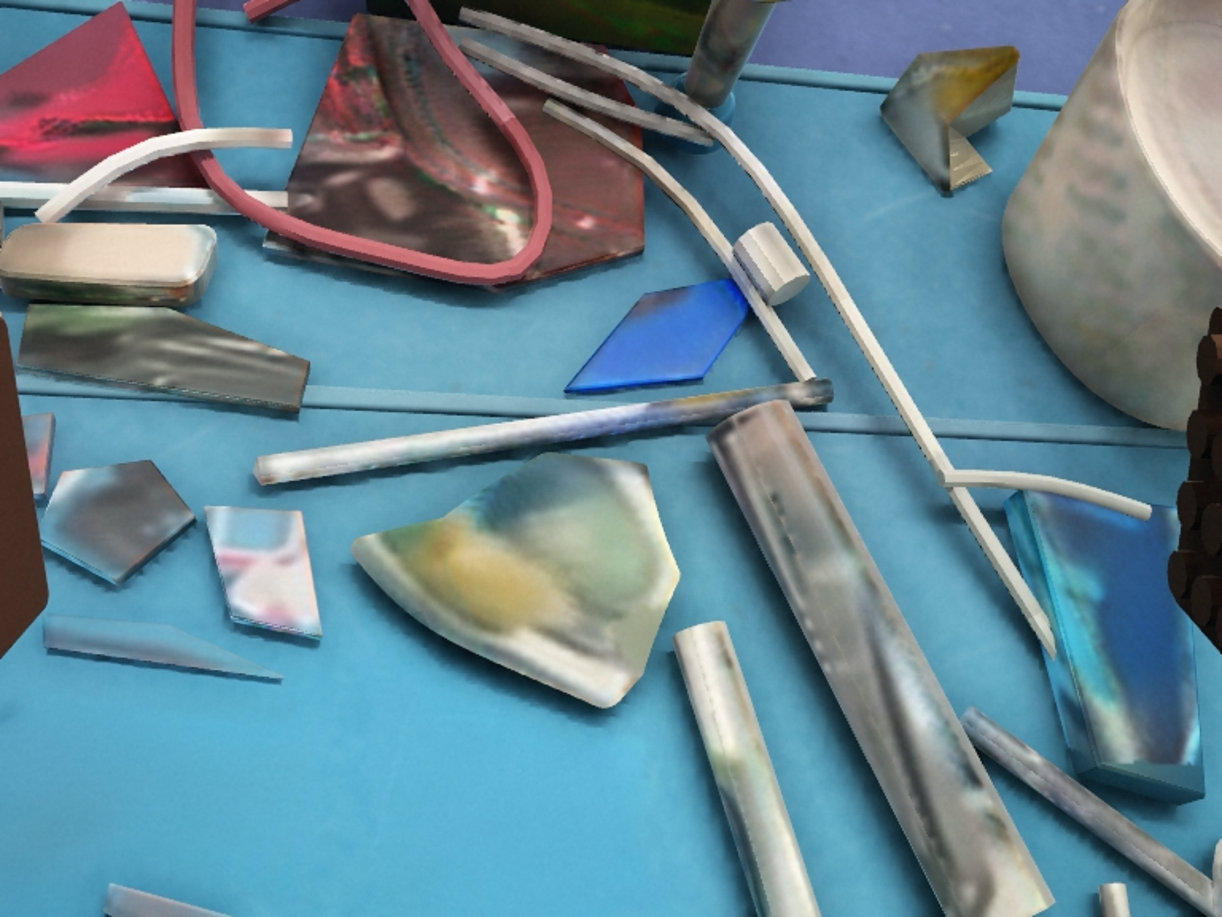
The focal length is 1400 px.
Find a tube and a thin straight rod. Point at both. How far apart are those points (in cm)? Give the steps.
Tube: pixel (939, 761), depth ≈ 24.7 cm
Thin straight rod: pixel (532, 427), depth ≈ 27.1 cm
Gap in the image plane ≈ 9.4 cm
Depth gap = 27.1 - 24.7 = 2.4 cm
Total distance = sqrt(gap in the image plane^2 + depth gap^2) = sqrt(9.4^2 + 2.4^2) = 9.7 cm
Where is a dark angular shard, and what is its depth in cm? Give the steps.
Location: (218, 355)
Opposite edges: (24, 329), (310, 372)
Size in the image = sqrt((310 - 24)^2 + (372 - 329)^2) = 289 px
True size ≈ 5.2 cm
Distance = focal length * true size / size in the image = 1400 * 5.2 / 289 = 25.2 cm
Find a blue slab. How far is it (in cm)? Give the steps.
Location: (1105, 596)
Opposite edges: (1090, 503), (1127, 790)
Size in the image = sqrt((1127 - 1090)^2 + (790 - 503)^2) = 289 px
True size ≈ 5.7 cm
Distance = focal length * true size / size in the image = 1400 * 5.7 / 289 = 27.6 cm
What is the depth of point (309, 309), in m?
0.277
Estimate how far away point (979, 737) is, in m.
0.264
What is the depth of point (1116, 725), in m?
0.266
